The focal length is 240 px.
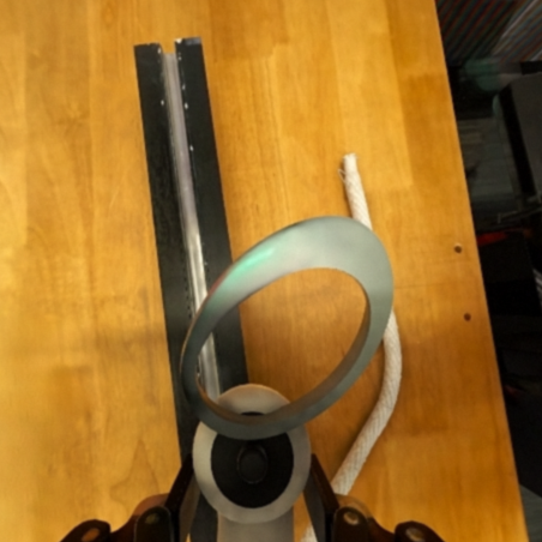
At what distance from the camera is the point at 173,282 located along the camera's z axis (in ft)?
0.687

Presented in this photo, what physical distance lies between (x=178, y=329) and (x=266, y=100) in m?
0.298

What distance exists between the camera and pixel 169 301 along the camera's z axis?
0.206m

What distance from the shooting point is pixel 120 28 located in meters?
0.319

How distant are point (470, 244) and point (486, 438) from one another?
0.223 m

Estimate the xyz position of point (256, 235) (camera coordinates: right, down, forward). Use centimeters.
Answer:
(-2.1, -3.6, 28.8)

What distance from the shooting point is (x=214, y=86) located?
0.319m

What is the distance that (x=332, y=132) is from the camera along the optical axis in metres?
0.325

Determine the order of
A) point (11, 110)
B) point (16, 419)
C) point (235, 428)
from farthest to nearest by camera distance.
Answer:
1. point (11, 110)
2. point (16, 419)
3. point (235, 428)

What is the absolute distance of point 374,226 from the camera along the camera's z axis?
0.308 meters

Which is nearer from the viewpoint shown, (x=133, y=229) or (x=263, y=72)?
(x=133, y=229)

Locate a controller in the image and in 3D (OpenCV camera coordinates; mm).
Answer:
(245, 468), at (-11, 78, 84)

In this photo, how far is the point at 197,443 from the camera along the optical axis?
9.7cm

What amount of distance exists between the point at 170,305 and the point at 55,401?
7.16 inches

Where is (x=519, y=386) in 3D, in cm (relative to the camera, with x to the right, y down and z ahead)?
(33.4, 16.4, 34.5)

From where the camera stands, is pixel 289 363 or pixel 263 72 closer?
pixel 289 363

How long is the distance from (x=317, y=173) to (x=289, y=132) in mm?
62

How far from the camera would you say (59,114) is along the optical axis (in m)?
0.287

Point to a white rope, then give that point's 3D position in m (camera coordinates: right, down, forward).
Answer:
(379,415), at (0.113, 0.158, 0.251)
